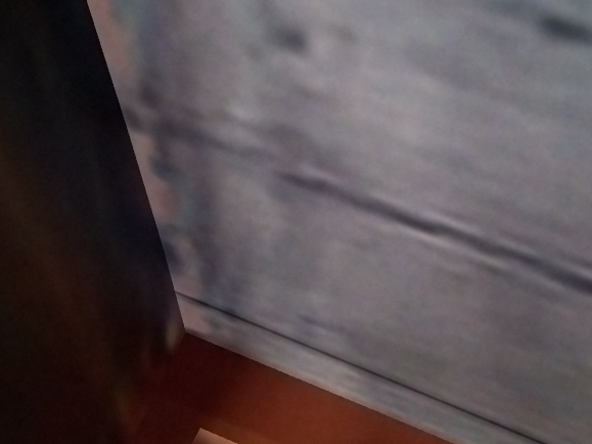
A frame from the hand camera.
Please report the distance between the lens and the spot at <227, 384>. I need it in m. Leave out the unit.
0.205

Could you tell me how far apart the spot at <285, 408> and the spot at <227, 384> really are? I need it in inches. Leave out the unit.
0.5

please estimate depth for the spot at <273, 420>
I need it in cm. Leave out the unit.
20.1

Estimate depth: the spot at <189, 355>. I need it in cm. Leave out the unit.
20.9

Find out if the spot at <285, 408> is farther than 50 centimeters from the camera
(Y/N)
N

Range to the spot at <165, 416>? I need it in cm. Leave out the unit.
20.3

